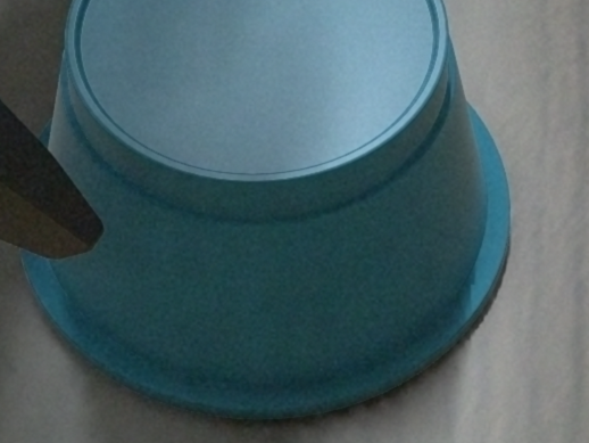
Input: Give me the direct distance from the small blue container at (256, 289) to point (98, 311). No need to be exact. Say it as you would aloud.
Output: Three centimetres
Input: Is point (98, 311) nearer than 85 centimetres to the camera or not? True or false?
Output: True
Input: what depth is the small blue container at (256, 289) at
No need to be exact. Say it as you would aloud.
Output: Thirty-nine centimetres
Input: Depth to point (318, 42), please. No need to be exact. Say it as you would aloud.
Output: Thirty-nine centimetres
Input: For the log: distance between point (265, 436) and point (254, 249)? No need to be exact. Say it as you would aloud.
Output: Three centimetres
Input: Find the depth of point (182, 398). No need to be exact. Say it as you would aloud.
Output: Forty centimetres
